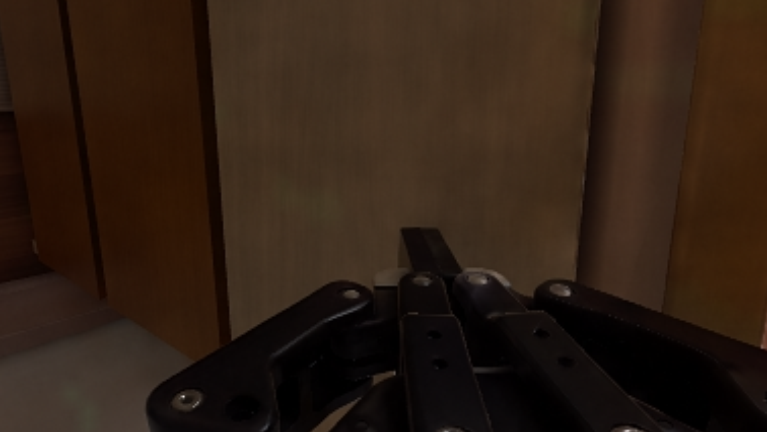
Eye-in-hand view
For alignment with the point at (x=358, y=238), what lateral step should the arm take?

0.7 inches left

For alignment with the point at (x=76, y=376), what lateral step should the arm take?

10.9 inches left

How far into the scene is the point at (x=76, y=376), counting from the camera?

approx. 19.4 inches

How far in the gripper's pointing direction does the point at (x=358, y=238) lie beyond the fingertips?

approx. 2.0 inches

